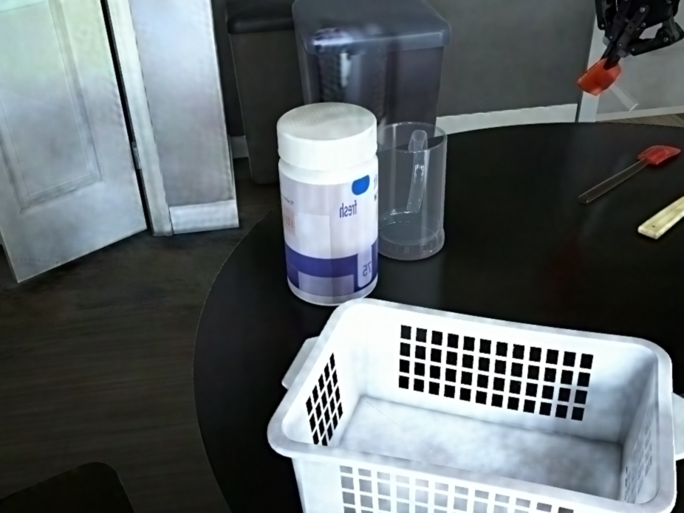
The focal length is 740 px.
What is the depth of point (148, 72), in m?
2.190
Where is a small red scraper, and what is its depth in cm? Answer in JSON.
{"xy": [654, 151], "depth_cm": 112.1}
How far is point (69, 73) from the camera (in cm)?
209.0
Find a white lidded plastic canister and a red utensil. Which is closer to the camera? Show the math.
White lidded plastic canister: pixel (322, 263), depth ≈ 82.8 cm
Red utensil: pixel (594, 83), depth ≈ 100.8 cm
Compare the depths: 82.8 < 100.8
Closer to the camera: white lidded plastic canister
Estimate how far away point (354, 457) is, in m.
0.531
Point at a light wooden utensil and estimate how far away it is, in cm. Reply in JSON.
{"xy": [662, 221], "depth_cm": 95.6}
